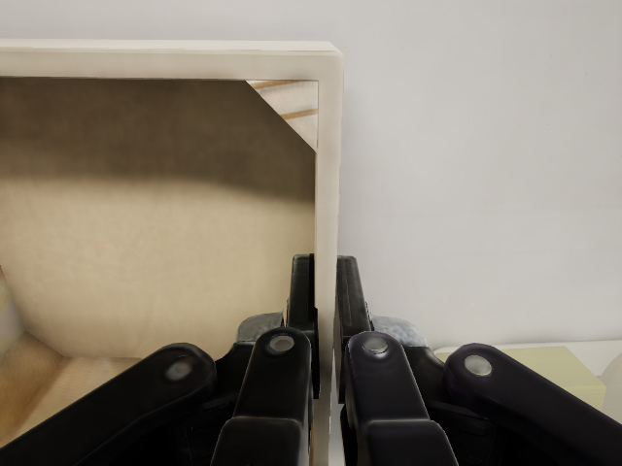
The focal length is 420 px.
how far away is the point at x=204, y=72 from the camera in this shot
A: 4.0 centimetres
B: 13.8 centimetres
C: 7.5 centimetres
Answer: C
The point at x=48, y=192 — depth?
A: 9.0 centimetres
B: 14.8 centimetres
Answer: B
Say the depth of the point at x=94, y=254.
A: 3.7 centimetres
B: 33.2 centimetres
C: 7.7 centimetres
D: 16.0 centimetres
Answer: D
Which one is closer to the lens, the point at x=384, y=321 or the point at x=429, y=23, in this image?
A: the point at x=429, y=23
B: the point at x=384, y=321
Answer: B
